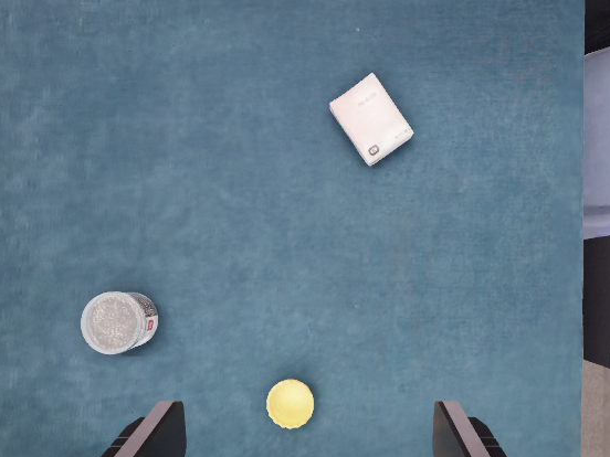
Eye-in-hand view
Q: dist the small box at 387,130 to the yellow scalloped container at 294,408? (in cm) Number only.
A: 29.8
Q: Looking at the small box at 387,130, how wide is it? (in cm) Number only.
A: 5.4
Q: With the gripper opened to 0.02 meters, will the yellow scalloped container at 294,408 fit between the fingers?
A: no
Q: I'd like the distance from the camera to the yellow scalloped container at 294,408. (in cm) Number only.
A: 41.1
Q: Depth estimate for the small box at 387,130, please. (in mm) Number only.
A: 393
